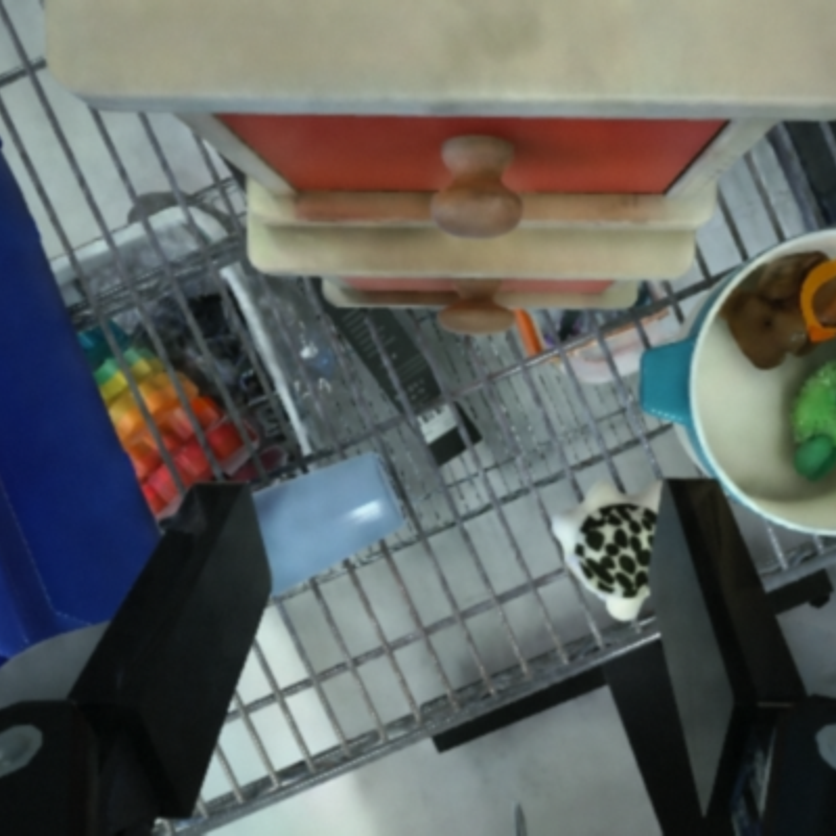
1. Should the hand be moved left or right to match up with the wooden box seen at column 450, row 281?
Left
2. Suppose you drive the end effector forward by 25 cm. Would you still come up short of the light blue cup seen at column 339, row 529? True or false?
False
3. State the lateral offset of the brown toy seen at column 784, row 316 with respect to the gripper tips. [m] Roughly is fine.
0.13 m to the right
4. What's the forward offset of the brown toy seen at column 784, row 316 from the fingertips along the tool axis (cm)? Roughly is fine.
20 cm
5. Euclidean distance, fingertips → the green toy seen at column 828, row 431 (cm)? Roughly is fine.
27 cm
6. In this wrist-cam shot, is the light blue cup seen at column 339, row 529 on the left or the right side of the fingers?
Left
